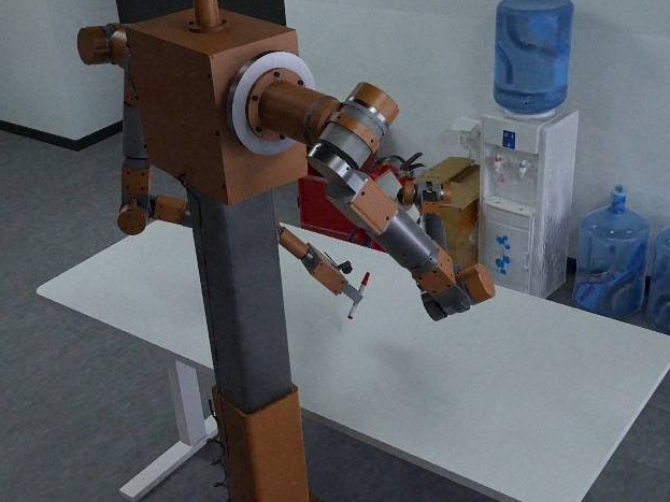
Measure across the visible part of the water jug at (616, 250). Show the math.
Actual size ≈ 26.1 cm
Endpoints: (577, 247), (648, 254)
Apparent size = √((648 - 577)² + (254 - 247)²) = 71 px
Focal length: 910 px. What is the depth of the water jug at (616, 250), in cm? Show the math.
Distance = focal length · actual size / apparent size = 910 · 26.1 / 71 = 334.5 cm
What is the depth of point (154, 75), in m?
1.557
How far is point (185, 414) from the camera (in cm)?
302.8
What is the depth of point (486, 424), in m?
1.994
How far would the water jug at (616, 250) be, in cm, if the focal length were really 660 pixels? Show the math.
Distance = focal length · actual size / apparent size = 660 · 26.1 / 71 = 242.6 cm
